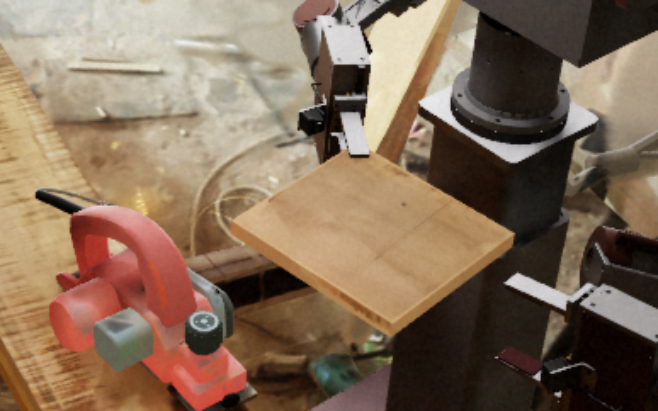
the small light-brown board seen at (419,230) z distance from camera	1.8 metres
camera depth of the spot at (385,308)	1.7 metres
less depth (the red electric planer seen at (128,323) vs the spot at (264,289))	the red electric planer seen at (128,323)
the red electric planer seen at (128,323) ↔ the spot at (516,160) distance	0.5 metres
